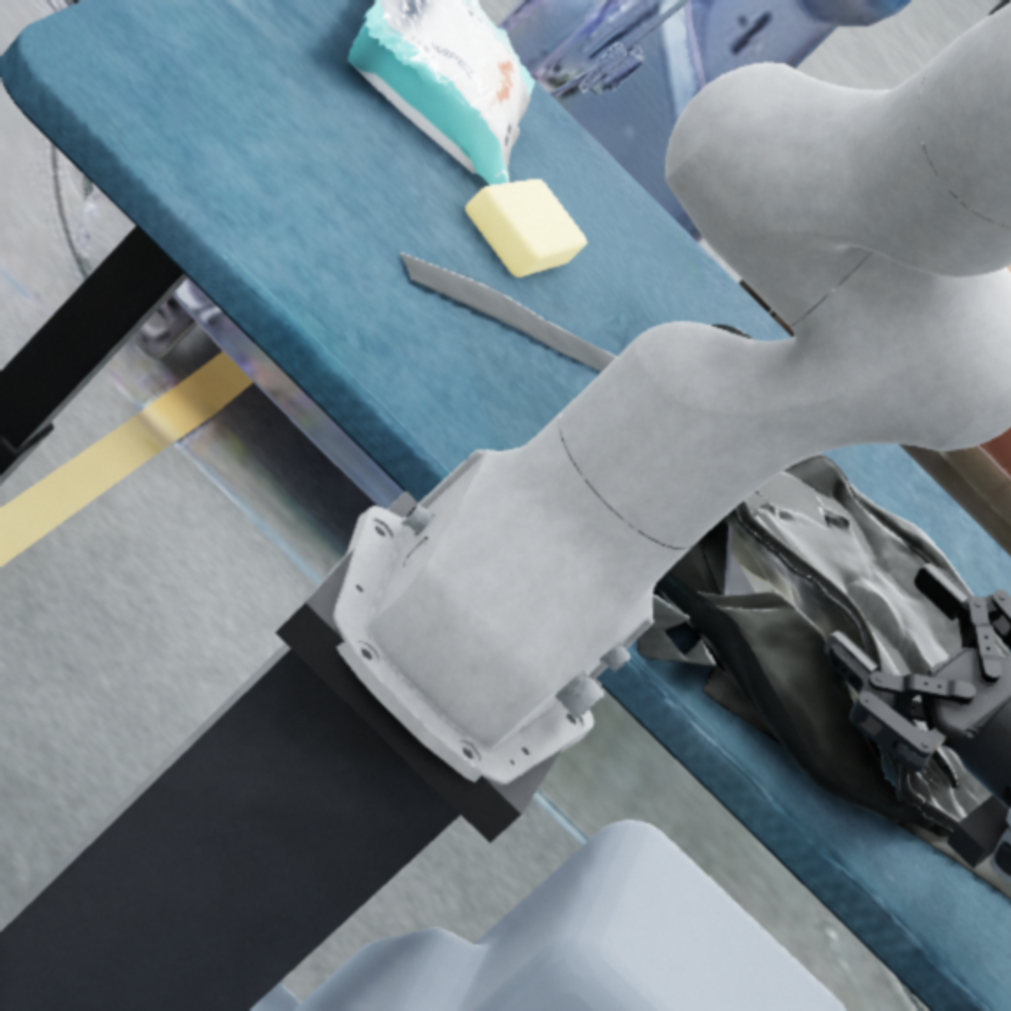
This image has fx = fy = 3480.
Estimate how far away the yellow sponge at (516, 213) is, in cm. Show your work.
True size ≈ 7.9 cm
Edges: (495, 184), (556, 266)
Size in the image = sqrt((556 - 495)^2 + (266 - 184)^2) = 102 px
Distance = focal length * true size / size in the image = 3480 * 7.9 / 102 = 269.5 cm
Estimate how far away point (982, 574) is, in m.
2.856
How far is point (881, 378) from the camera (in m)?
1.929
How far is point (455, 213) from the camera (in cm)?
256.5
